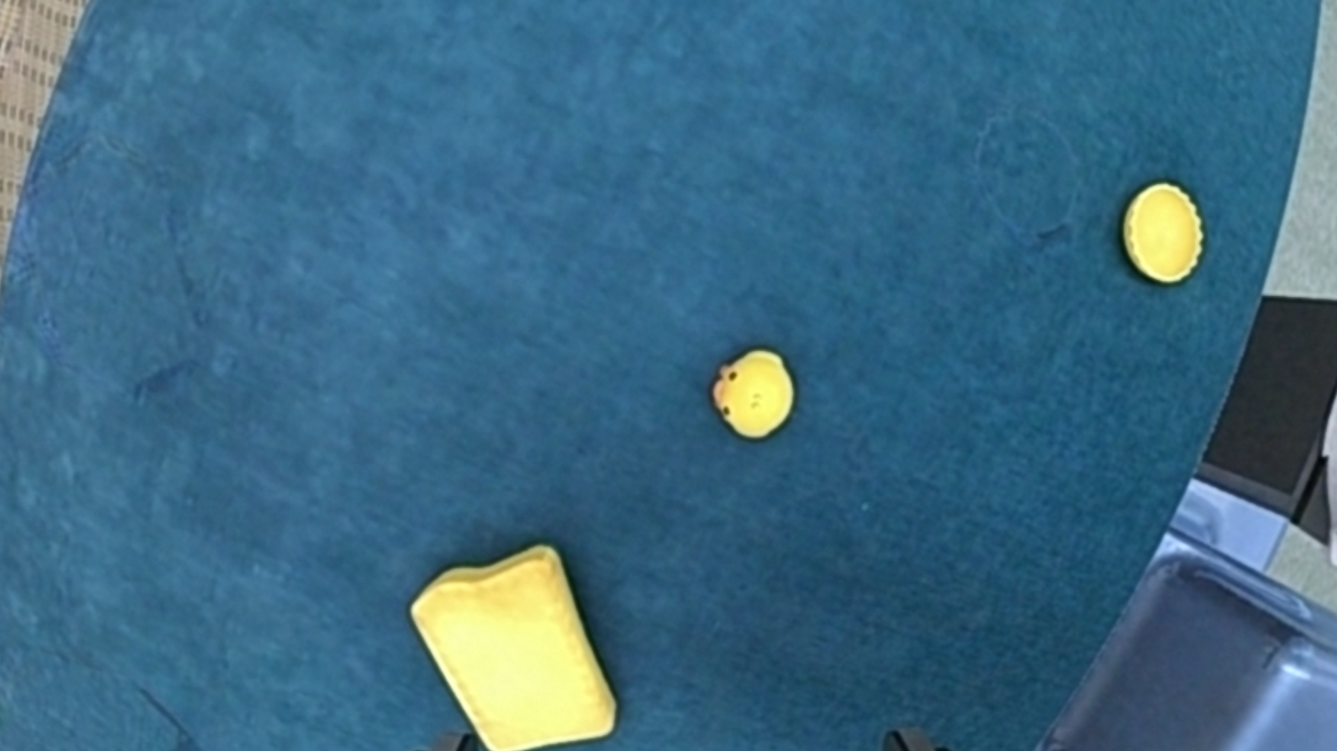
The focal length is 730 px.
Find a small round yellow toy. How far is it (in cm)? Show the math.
Location: (750, 406)
Endpoints: (737, 361), (771, 429)
Apparent size = √((771 − 737)² + (429 − 361)²) = 76 px
Actual size ≈ 3.2 cm
Depth = focal length × actual size ÷ apparent size = 730 × 3.2 ÷ 76 = 30.7 cm
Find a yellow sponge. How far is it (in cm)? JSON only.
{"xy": [545, 695], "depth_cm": 31.2}
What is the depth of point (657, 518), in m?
0.332
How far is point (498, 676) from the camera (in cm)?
31.2
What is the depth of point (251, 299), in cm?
32.4
